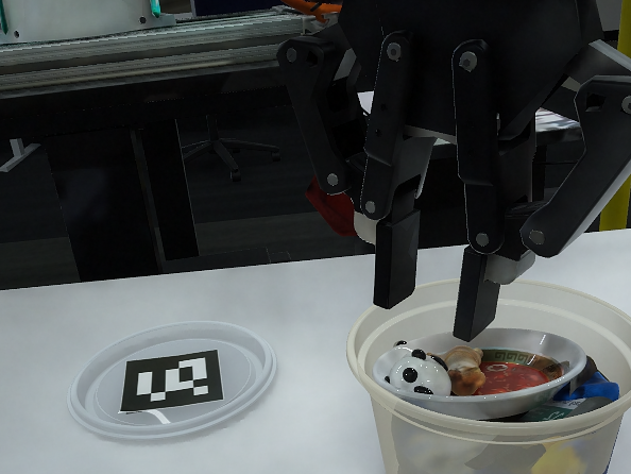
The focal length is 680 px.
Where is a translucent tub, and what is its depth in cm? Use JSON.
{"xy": [439, 471], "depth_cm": 24.6}
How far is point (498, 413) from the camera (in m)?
0.248
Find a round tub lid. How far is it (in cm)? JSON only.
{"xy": [149, 367], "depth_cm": 40.5}
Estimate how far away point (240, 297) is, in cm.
49.5
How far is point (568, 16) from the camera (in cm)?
18.4
